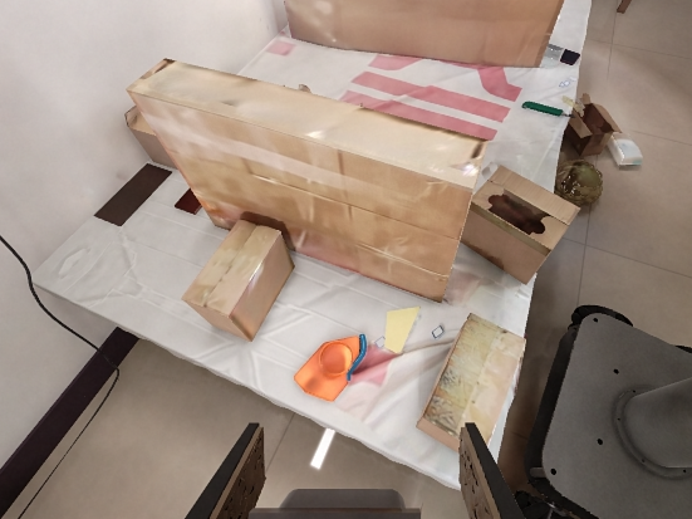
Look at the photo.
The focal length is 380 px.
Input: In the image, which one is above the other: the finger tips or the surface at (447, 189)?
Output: In the image, the surface at (447, 189) is above the finger tips.
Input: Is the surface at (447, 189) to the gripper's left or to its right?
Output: Hmm, right.
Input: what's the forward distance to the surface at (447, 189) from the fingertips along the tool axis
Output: Roughly 41.6 centimeters.
